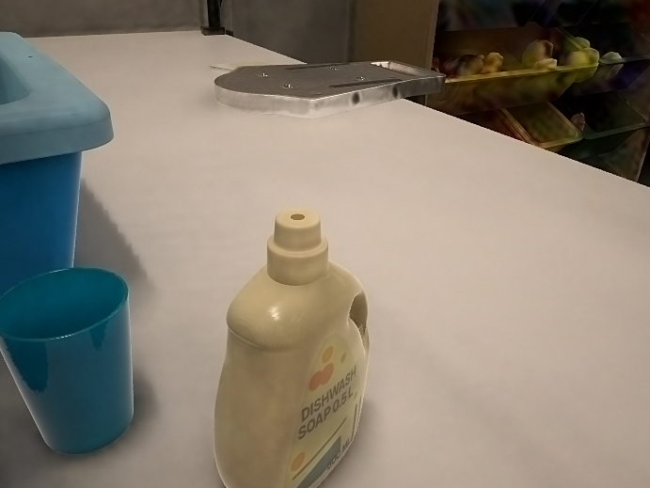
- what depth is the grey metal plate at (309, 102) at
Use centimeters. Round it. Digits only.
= 55
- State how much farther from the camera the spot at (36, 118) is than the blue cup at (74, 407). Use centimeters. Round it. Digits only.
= 3
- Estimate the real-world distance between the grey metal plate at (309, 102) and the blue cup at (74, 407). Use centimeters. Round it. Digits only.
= 43
